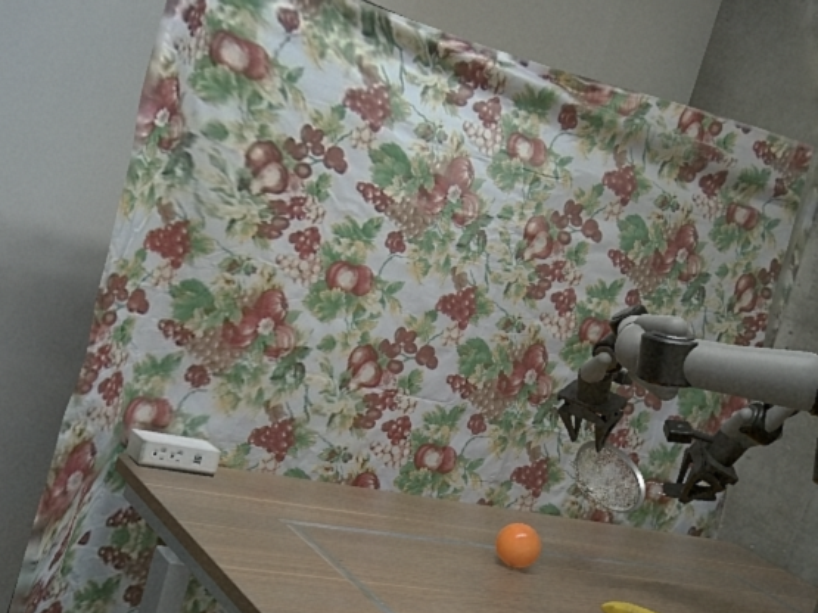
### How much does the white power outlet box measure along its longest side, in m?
about 0.16 m

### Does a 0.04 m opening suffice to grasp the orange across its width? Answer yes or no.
no

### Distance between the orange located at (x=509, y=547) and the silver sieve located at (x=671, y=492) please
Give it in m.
about 0.30 m

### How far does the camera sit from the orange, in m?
about 2.25 m

